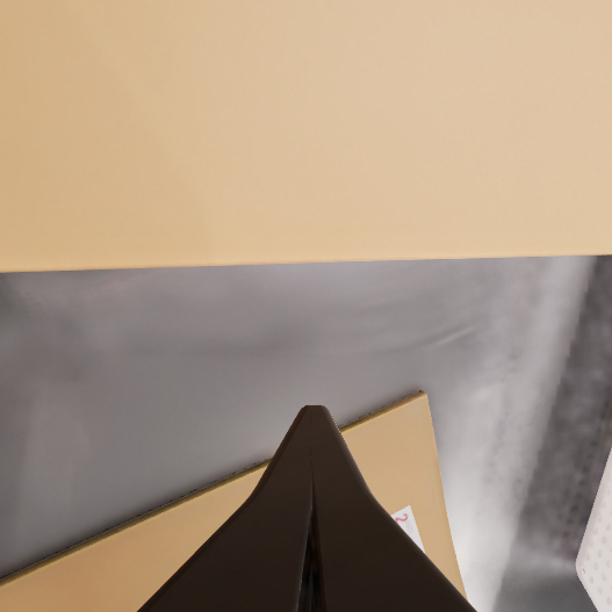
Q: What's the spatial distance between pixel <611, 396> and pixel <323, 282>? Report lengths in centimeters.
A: 27.8 cm
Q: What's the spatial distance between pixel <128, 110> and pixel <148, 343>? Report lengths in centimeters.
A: 27.9 cm
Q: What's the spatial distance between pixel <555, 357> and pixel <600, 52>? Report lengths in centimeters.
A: 37.7 cm
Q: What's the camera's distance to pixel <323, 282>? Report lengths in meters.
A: 0.401 m
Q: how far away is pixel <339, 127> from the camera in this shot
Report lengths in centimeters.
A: 12.4 cm
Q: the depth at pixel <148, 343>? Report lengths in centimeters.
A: 37.6 cm
